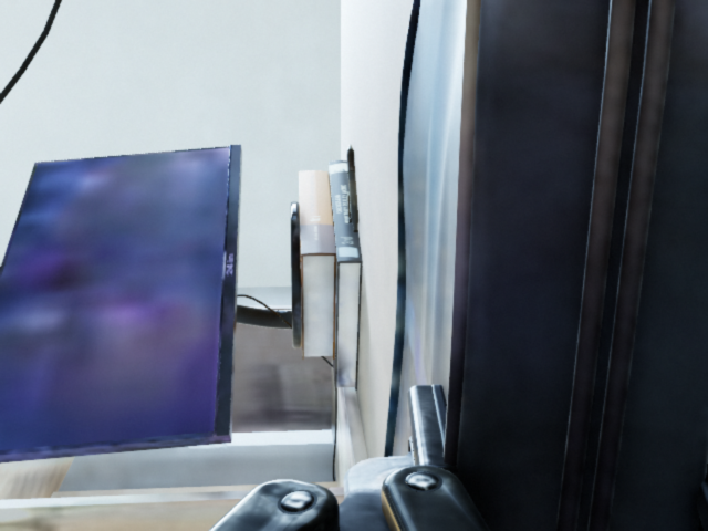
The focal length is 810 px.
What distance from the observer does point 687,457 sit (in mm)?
120

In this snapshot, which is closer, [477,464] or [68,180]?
[477,464]

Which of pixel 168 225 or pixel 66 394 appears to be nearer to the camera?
pixel 66 394

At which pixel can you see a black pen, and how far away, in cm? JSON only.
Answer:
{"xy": [352, 177], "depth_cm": 105.0}

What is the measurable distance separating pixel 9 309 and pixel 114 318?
0.143 metres

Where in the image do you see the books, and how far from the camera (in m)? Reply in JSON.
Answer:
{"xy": [351, 319], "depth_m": 1.020}

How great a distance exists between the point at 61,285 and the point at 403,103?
0.918 metres

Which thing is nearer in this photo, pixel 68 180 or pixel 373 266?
pixel 373 266

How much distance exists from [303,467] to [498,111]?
1372 millimetres

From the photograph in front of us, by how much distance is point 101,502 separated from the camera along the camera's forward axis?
0.852 meters

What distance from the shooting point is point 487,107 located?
110 millimetres

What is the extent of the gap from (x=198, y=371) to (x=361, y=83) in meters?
0.390

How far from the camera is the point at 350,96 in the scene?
1136 mm

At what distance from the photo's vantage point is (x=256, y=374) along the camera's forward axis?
1.463 m

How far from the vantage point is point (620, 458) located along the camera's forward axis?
12.2 cm

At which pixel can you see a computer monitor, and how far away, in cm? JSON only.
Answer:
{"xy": [158, 315], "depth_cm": 102.7}

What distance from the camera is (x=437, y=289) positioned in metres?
0.177

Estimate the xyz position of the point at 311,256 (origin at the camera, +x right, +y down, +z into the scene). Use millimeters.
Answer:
(-52, -11, 988)

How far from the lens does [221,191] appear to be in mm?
1194

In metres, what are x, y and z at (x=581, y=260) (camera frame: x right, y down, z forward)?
(0.032, -0.001, 0.115)
